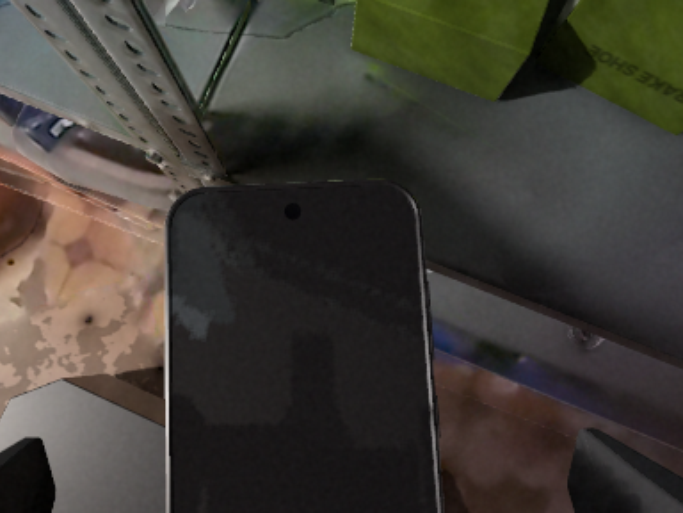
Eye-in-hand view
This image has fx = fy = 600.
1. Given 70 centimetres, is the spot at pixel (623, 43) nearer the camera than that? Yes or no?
yes
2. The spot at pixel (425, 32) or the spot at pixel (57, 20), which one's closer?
the spot at pixel (57, 20)
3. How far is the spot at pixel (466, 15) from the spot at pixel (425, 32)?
about 3 centimetres
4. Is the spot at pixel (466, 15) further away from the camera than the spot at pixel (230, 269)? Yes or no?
yes
